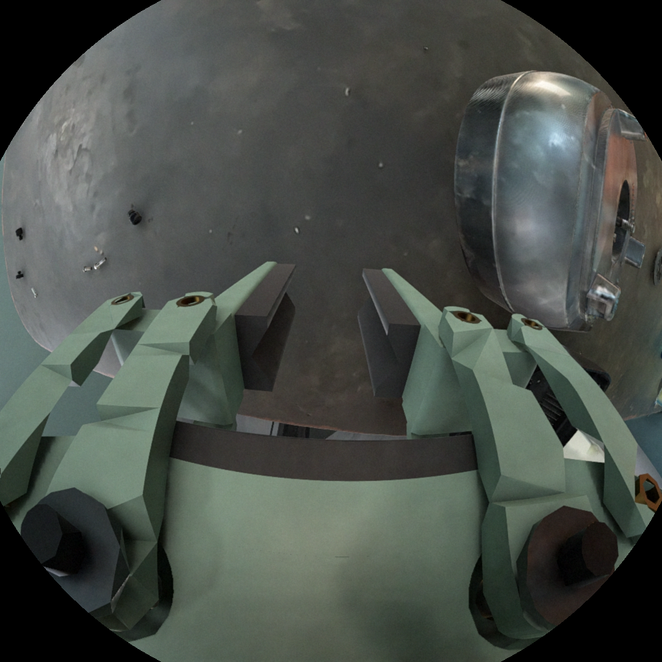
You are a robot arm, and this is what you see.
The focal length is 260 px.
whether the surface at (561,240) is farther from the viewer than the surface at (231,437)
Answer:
yes
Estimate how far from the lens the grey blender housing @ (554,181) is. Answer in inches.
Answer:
2 inches
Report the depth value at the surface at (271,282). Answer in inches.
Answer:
3 inches
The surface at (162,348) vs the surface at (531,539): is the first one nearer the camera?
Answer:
no
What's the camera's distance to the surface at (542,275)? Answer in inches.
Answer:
3 inches
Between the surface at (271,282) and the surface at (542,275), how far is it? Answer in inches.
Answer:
4 inches
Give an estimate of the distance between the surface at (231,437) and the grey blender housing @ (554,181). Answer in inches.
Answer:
4 inches
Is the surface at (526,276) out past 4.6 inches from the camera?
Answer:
no
